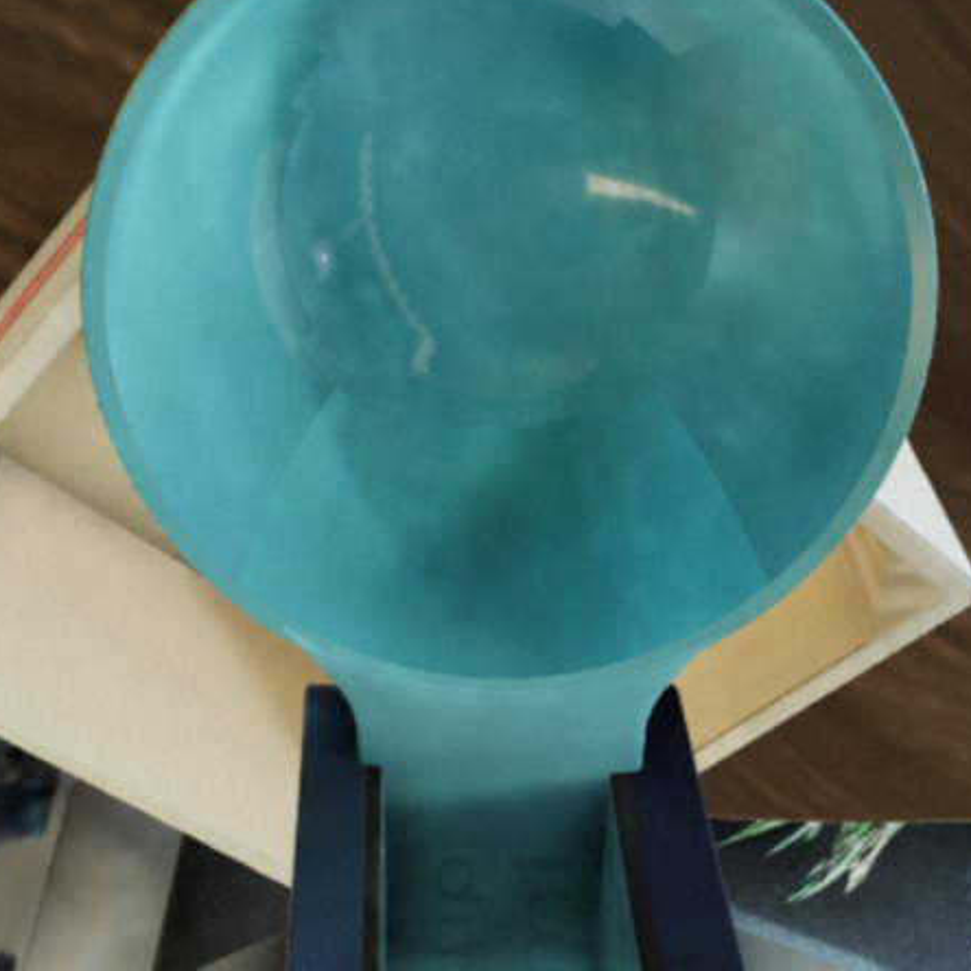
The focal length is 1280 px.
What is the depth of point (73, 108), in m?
0.214
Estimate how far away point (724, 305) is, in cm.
11.6
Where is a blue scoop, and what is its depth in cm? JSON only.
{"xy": [442, 412], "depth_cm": 12.3}
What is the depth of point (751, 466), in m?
0.108
